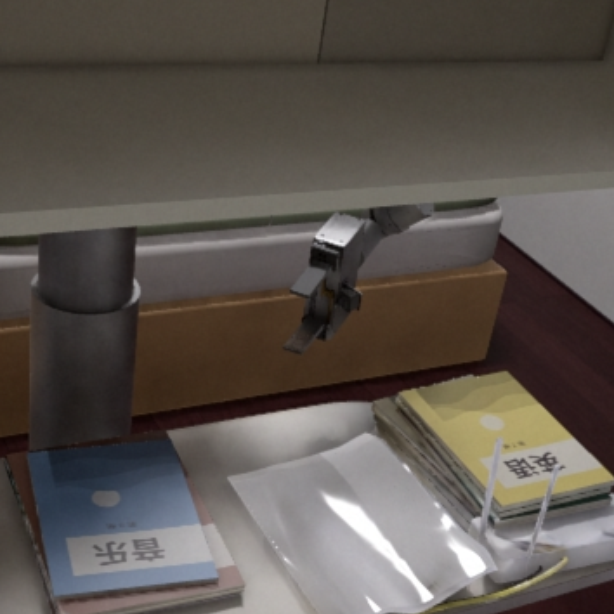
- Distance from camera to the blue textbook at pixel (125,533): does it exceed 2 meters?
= no
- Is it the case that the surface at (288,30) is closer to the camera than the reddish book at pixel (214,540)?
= yes
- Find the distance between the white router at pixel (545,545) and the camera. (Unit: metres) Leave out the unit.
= 1.38
